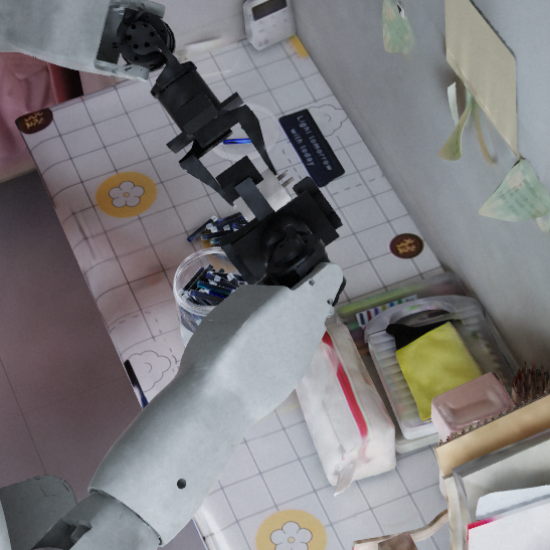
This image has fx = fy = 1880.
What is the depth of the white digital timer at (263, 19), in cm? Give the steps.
Real size ~ 7.1 cm
Edges: (245, 23), (292, 13)
Apparent size = sqrt((292 - 245)**2 + (23 - 13)**2) = 48 px
Depth = focal length * real size / apparent size = 1880 * 7.1 / 48 = 278.1 cm
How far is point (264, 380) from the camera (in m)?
1.868
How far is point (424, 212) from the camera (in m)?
2.372
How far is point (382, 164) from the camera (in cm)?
248.2
